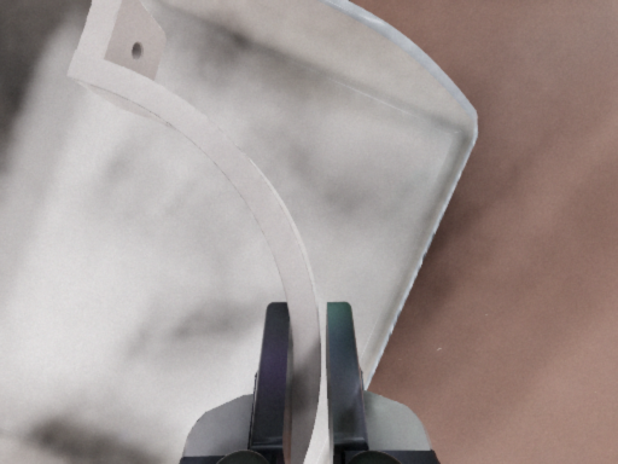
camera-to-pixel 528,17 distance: 0.20m.
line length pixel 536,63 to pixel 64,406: 0.34m.
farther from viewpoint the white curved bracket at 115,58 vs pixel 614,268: Pixel 614,268.
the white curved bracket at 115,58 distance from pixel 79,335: 0.16m.
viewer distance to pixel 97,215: 0.18m.
